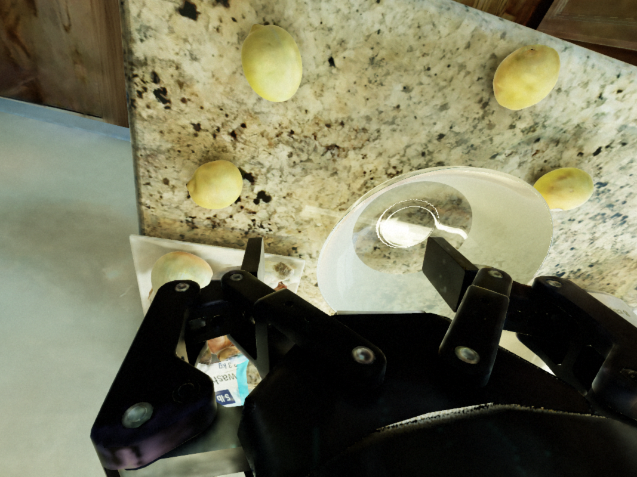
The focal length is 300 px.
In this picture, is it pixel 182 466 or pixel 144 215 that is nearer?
pixel 182 466

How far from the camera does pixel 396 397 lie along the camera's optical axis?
7.1 centimetres

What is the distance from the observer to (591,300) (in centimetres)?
10.8

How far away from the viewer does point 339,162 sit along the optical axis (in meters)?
0.416

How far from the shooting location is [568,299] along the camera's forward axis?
4.24 inches

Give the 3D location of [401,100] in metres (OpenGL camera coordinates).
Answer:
(0.097, 0.166, -0.370)

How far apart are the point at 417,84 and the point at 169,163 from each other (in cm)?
32.9

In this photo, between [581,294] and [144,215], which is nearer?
[581,294]

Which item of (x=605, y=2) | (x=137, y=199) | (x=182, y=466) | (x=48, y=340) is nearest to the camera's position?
(x=182, y=466)

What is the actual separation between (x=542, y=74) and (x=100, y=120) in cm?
148.5

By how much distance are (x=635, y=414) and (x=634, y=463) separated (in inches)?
2.26

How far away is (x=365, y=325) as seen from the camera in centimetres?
9.4

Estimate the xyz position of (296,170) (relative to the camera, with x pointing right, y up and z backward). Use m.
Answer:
(-0.033, 0.094, -0.420)

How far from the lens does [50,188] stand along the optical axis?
864mm

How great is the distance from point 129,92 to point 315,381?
409 mm

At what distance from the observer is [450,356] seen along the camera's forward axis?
75mm

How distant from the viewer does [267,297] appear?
9.3cm
